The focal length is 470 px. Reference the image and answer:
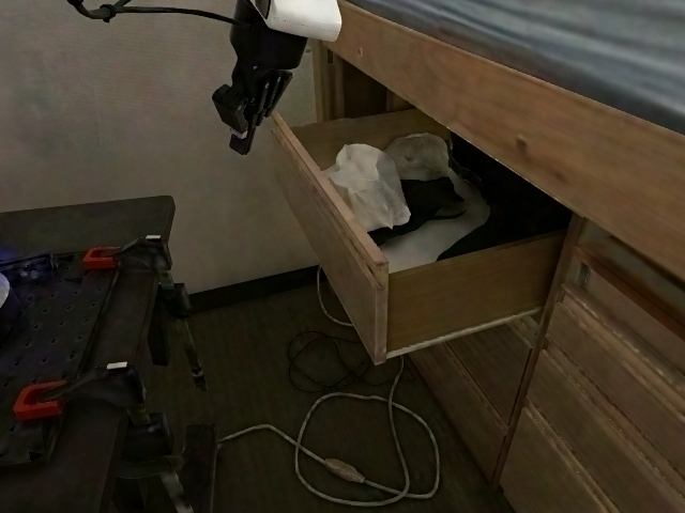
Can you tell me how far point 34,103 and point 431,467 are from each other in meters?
1.262

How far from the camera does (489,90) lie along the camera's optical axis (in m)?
0.587

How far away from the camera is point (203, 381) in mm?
715

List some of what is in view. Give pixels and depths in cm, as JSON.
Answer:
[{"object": "white power cable", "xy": [353, 476], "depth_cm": 108.4}, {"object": "drawer", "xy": [468, 423], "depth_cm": 112.2}]

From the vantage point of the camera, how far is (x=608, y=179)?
44.8cm

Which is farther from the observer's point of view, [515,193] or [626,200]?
[515,193]

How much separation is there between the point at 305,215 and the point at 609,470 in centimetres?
65.1

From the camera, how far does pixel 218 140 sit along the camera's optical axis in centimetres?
129.5

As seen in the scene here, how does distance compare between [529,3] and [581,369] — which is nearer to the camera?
[529,3]

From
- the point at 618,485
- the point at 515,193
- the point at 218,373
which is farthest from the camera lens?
the point at 218,373

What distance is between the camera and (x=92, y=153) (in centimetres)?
119.8

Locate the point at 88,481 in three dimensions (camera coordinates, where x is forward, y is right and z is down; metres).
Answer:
(0.371, -0.199, 0.177)

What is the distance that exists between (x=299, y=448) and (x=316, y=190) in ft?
2.181

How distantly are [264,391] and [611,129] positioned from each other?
109.9 centimetres

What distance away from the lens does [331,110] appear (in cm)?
125.9

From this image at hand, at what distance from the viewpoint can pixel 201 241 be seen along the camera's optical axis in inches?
56.67

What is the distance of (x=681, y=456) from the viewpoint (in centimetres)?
56.3

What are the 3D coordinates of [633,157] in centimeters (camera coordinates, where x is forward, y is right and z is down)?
(41.8, 25.7, -8.8)
